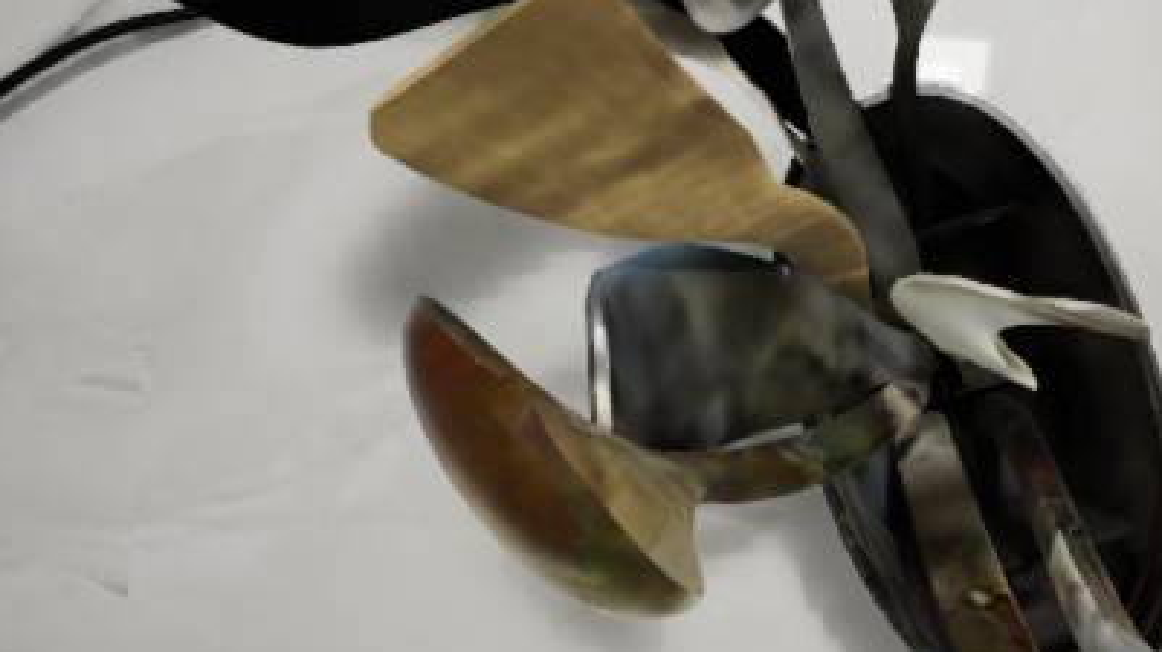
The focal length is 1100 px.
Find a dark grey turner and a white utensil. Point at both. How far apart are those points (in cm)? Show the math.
Dark grey turner: at (725, 372), depth ≈ 31.6 cm
White utensil: at (969, 340), depth ≈ 32.4 cm
Gap in the image plane ≈ 7.2 cm
Depth gap = 32.4 − 31.6 = 0.8 cm
Distance = √(gap in the image plane² + depth gap²) = √(7.2² + 0.8²) = 7.2 cm
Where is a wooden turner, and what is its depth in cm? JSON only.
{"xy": [514, 91], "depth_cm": 20.2}
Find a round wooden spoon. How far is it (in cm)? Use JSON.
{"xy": [581, 540], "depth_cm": 18.1}
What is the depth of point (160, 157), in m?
0.514
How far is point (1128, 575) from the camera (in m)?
0.372
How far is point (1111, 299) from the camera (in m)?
0.349
